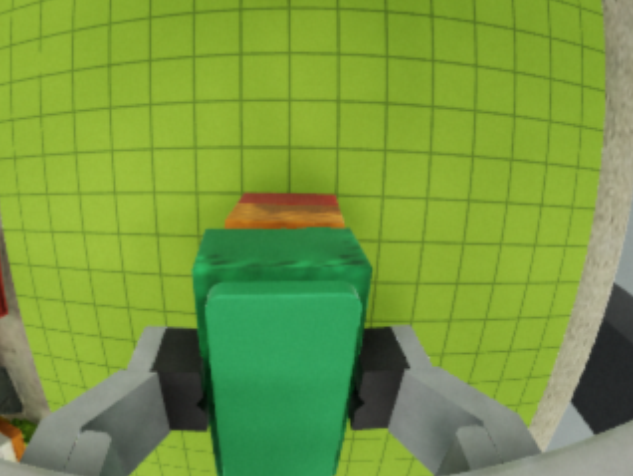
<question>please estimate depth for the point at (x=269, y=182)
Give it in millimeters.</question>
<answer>135mm</answer>
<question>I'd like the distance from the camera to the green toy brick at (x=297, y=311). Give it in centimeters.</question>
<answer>6.6cm</answer>
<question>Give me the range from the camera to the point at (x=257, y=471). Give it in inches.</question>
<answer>3.3in</answer>
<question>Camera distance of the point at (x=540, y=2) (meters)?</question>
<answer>0.117m</answer>
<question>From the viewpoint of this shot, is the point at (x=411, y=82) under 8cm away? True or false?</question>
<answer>false</answer>
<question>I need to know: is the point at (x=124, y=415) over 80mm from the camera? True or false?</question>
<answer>false</answer>
